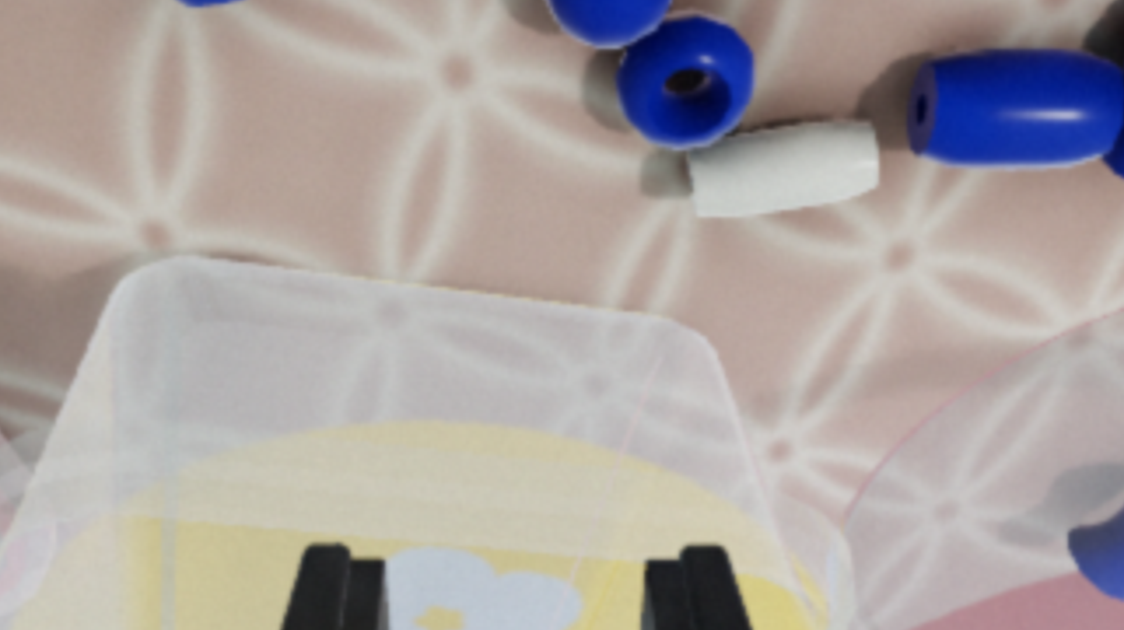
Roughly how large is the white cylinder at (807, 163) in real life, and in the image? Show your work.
Physical size: about 2.4 cm
Endpoints: (690, 184), (878, 152)
Apparent size = sqrt((878 - 690)^2 + (184 - 152)^2) = 191 px
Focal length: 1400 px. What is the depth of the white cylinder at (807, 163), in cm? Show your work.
Depth = focal length * physical size / apparent size = 1400 * 2.4 / 191 = 17.6 cm
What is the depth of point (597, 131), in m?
0.186
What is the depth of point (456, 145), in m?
0.187
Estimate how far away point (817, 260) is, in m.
0.205
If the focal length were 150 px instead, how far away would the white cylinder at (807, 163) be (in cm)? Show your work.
Depth = focal length * physical size / apparent size = 150 * 2.4 / 191 = 1.9 cm
